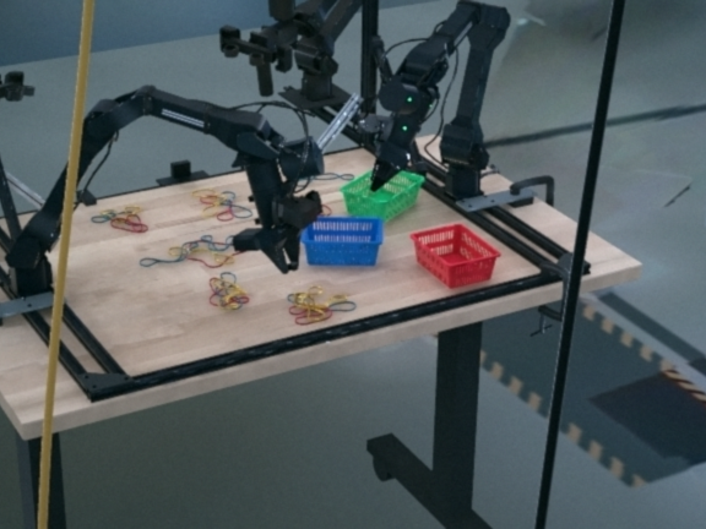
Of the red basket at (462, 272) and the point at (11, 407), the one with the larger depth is the red basket at (462, 272).
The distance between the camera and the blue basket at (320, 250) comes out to 3.04 metres.
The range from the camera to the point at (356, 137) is 3.61 metres.
